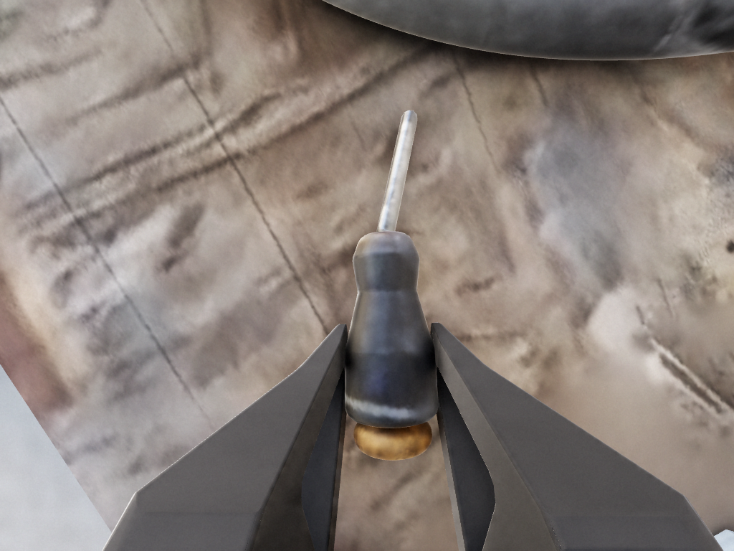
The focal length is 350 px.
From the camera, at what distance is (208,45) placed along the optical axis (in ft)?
0.50

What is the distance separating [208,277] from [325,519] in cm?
10.8

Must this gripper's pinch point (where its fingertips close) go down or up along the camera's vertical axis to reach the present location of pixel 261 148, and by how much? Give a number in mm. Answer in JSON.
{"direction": "up", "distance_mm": 76}

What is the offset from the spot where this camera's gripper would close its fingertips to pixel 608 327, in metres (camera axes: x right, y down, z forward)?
(0.096, 0.001, 0.030)

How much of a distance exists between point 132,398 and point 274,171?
0.391 feet

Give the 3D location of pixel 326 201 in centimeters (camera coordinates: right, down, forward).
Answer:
(-1.8, -3.2, 15.0)

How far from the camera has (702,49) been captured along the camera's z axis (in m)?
0.12

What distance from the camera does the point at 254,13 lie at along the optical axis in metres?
0.15

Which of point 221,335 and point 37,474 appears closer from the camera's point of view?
point 221,335

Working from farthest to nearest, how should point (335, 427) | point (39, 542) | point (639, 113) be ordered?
point (39, 542) → point (639, 113) → point (335, 427)

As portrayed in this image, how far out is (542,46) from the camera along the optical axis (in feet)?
0.43

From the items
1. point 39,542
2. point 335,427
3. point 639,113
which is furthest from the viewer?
point 39,542

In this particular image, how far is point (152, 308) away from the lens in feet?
0.50

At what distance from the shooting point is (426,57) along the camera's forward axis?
14.9cm

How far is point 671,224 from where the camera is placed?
0.485 ft

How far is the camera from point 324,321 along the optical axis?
152 millimetres

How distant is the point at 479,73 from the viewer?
14.8cm

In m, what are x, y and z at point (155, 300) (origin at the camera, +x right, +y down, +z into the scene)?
(-0.094, 0.011, 0.153)

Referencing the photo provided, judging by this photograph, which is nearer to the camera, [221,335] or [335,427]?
[335,427]

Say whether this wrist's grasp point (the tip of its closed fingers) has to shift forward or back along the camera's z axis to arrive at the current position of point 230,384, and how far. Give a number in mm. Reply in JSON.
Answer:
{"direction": "forward", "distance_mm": 34}

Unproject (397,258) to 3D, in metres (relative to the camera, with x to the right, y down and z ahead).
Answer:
(0.009, -0.005, 0.102)

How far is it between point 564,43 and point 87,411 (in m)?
0.25

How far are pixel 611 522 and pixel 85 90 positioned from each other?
0.22m

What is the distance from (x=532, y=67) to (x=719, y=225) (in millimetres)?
105

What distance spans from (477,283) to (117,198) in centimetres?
16.3

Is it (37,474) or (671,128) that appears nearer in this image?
(671,128)

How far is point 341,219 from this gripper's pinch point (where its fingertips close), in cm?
5.9
